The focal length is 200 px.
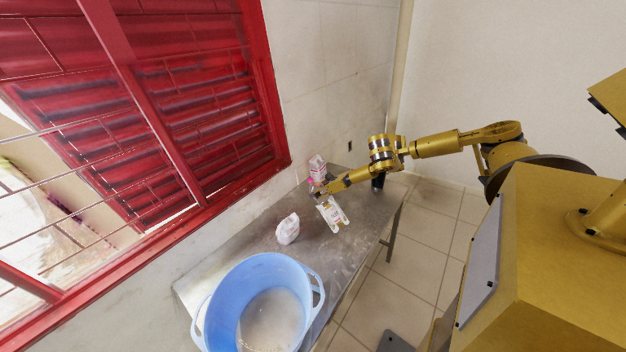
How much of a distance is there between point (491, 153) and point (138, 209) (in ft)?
4.15

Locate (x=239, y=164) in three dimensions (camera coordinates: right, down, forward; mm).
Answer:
(-406, -65, 1080)

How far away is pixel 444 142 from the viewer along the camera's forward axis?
0.66 m

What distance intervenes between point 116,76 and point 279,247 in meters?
0.86

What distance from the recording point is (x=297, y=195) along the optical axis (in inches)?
47.68

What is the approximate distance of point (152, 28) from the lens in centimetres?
66.5

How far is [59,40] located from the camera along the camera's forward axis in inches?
21.16

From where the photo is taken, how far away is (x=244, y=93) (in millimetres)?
964

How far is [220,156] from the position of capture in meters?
0.97

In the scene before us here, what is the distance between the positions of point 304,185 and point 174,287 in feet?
2.65

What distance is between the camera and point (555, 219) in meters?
0.27

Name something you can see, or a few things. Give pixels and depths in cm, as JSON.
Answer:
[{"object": "white crumpled paper bag", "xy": [286, 226], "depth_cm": 87.0}, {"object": "blue plastic basin", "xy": [258, 321], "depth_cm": 65.7}]

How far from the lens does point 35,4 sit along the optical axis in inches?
19.54

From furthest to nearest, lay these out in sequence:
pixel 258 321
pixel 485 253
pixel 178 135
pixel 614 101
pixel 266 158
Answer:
pixel 266 158 → pixel 178 135 → pixel 258 321 → pixel 485 253 → pixel 614 101

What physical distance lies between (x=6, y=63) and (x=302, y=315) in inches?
42.12

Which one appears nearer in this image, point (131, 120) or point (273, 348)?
point (273, 348)

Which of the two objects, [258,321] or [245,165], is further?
[245,165]

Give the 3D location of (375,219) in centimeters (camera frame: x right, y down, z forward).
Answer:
(31.6, 22.1, 99.3)
